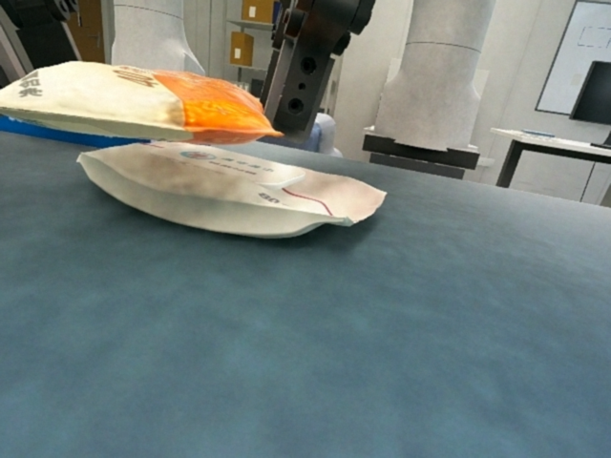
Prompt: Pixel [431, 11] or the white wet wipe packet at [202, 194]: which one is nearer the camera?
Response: The white wet wipe packet at [202, 194].

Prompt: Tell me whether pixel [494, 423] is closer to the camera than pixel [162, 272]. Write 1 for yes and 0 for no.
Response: 1

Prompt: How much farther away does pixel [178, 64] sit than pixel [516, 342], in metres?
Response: Approx. 0.475 metres.

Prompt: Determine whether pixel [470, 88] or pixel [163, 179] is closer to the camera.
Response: Pixel [163, 179].

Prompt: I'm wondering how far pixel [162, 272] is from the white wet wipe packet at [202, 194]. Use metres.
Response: Approx. 0.044 metres.

